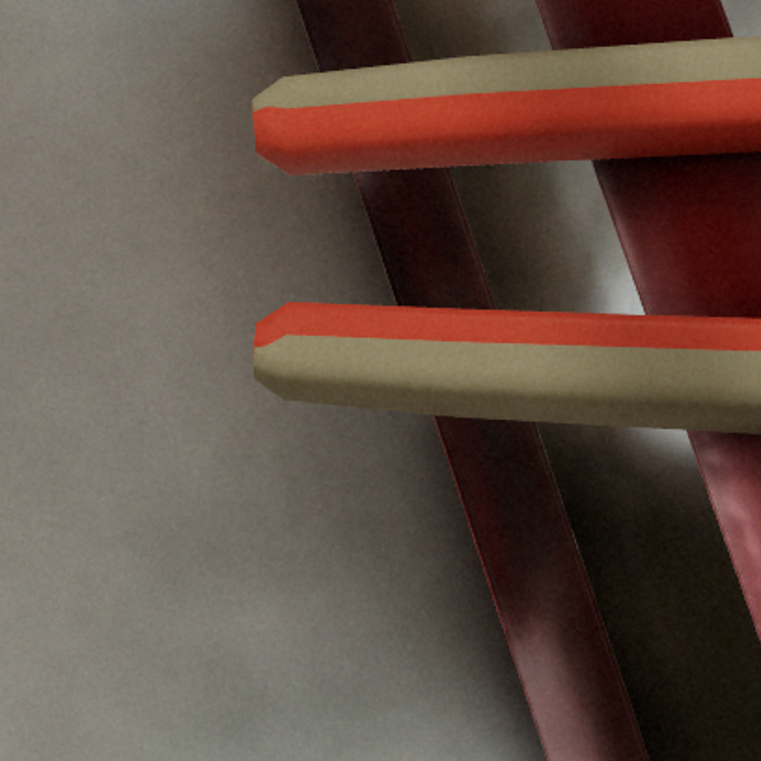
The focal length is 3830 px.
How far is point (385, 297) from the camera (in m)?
1.036
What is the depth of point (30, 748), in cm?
100.0
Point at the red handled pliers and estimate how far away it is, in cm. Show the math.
Pixel: (422, 353)
Edges: (621, 426), (623, 313)
Apparent span = √((623 − 621)² + (426 − 313)²) = 113 px
Physical span ≈ 2.0 cm
Distance = focal length × physical span / apparent span = 3830 × 2.0 / 113 = 67.8 cm
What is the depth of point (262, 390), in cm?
102.8
